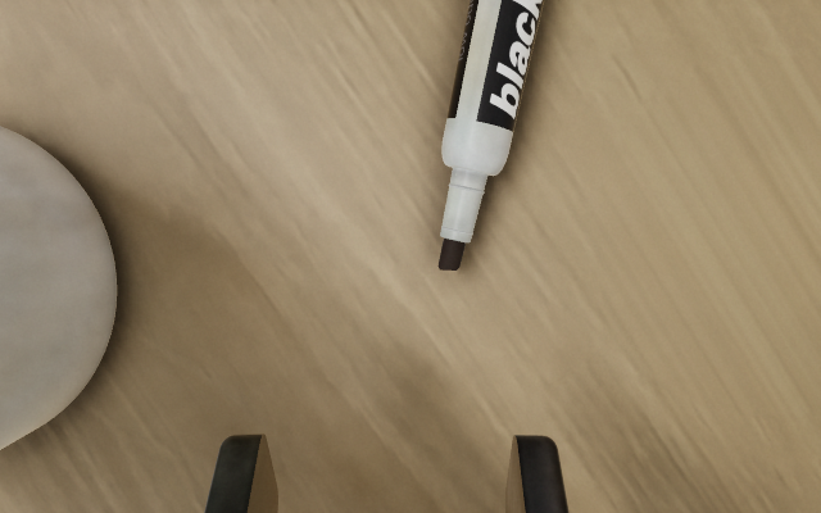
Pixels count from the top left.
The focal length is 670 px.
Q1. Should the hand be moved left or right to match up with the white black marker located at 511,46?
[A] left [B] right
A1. B

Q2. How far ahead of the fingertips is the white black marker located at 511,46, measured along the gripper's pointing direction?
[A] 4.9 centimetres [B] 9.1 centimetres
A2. B

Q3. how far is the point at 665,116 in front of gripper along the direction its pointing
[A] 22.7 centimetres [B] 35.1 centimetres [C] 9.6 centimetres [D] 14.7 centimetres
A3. C

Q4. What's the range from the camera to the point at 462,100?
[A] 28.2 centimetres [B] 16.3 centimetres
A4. B

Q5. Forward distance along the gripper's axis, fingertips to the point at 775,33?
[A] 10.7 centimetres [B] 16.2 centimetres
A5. A

